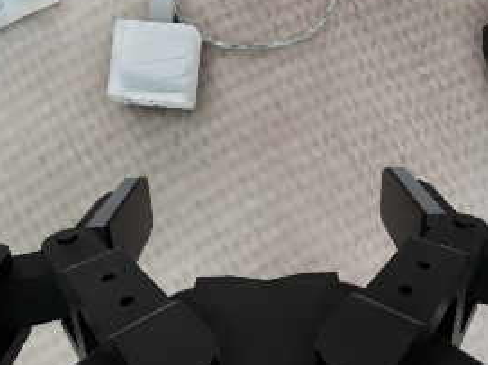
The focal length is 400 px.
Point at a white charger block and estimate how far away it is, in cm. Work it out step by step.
Pixel: (143, 65)
Opposite edges: (111, 59), (197, 67)
Size in pixels = √((197 − 111)² + (67 − 59)²) = 86 px
True size ≈ 5.3 cm
Distance from the camera = focal length × true size ÷ size in pixels = 400 × 5.3 ÷ 86 = 24.7 cm
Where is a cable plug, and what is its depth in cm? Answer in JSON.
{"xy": [164, 13], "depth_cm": 25.9}
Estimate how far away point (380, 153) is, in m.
0.273
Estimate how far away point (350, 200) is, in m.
0.271
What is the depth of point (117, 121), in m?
0.271
